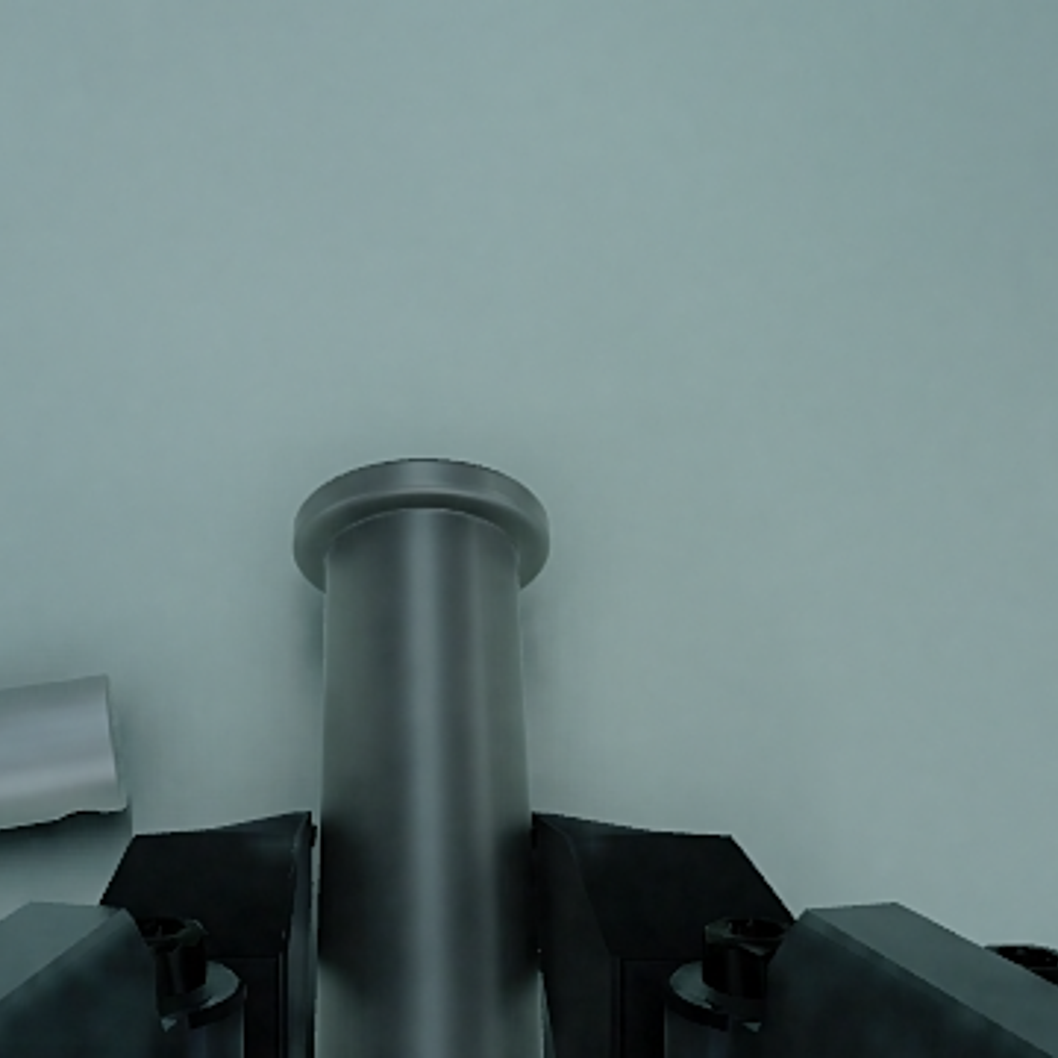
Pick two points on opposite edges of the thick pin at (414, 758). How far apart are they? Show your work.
Real size ≈ 1.9 cm
Endpoints: (321, 758), (528, 758)
Size in pixels = 528 - 321 = 207 px
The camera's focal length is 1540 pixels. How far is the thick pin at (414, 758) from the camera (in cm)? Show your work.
Depth = focal length · real size / size in pixels = 1540 · 1.9 / 207 = 14.1 cm
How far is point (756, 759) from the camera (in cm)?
16.0
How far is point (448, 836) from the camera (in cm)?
13.2
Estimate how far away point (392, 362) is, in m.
0.190
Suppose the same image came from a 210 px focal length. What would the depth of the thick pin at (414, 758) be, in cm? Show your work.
Depth = focal length · real size / size in pixels = 210 · 1.9 / 207 = 1.9 cm
